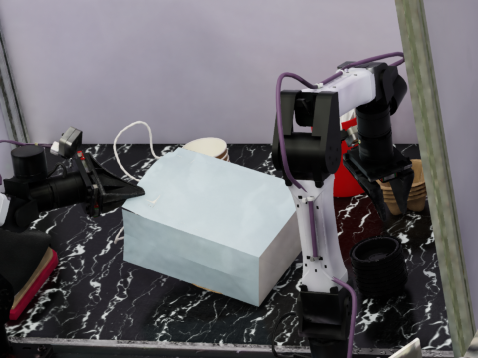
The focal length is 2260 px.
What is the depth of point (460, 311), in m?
3.181
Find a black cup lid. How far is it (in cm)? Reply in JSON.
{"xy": [376, 250], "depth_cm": 386.2}
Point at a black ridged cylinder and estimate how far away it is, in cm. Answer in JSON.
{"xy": [395, 290], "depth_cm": 383.1}
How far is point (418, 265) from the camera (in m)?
3.929
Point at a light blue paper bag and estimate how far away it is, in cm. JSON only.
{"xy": [230, 233], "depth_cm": 384.9}
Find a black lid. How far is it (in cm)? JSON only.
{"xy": [363, 267], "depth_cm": 380.8}
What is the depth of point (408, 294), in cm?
385.1
